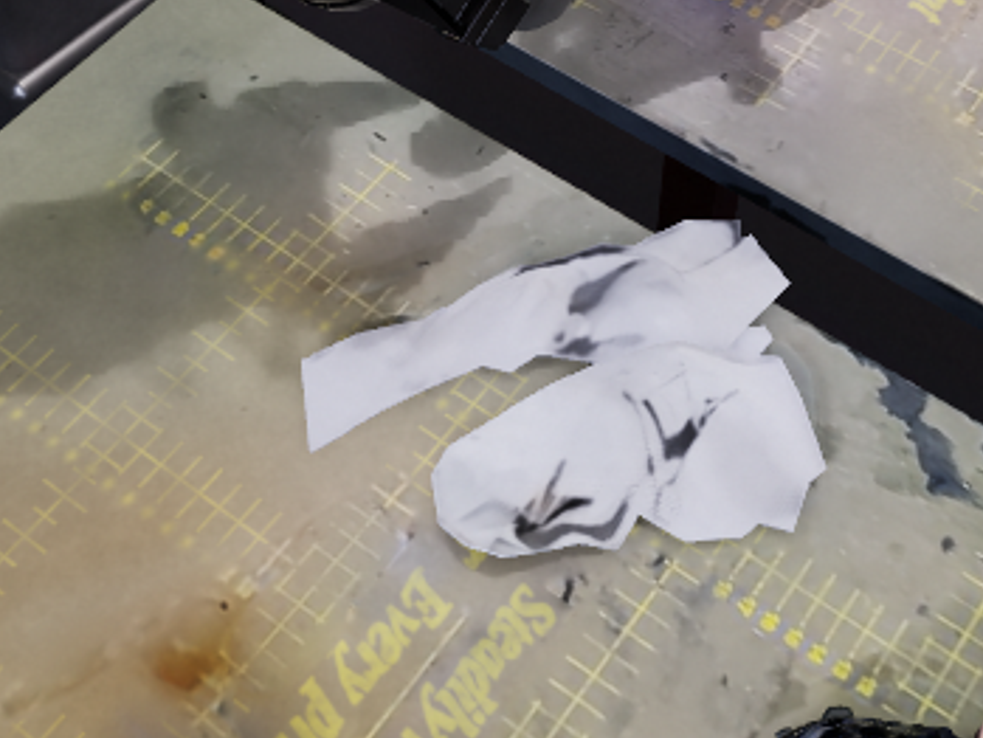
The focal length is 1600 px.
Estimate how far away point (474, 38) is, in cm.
47.8
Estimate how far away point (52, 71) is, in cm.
92.1
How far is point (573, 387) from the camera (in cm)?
62.1
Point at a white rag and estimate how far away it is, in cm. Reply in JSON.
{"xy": [592, 438], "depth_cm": 60.1}
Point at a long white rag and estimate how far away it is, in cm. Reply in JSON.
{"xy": [578, 299], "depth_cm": 64.5}
